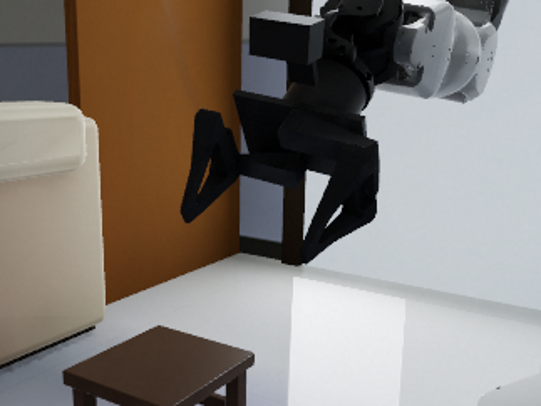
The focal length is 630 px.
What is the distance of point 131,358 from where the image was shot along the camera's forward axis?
147.6 centimetres

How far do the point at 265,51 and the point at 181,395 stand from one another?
1.052 m

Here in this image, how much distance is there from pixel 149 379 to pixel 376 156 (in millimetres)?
1097

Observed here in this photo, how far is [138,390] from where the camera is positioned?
4.345 ft

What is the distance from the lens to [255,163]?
0.481m

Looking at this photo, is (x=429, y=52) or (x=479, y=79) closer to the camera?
(x=429, y=52)

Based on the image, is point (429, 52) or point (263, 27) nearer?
point (263, 27)

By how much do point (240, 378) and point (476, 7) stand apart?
999 mm

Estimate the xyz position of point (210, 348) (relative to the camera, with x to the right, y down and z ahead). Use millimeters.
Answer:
(-152, 361, 1545)

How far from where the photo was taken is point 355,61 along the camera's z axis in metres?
0.478

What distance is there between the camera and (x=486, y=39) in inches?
32.56

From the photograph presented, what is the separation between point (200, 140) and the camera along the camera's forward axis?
44.7 centimetres

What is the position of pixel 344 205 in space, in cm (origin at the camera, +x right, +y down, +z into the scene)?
(5.1, 0.2, 44.2)

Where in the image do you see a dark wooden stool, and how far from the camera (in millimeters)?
(186, 373), 1407 millimeters

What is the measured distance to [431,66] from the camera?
1.902 ft

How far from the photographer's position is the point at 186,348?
5.054 ft

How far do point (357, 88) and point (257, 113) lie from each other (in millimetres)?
79

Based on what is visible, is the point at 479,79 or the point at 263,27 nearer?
the point at 263,27
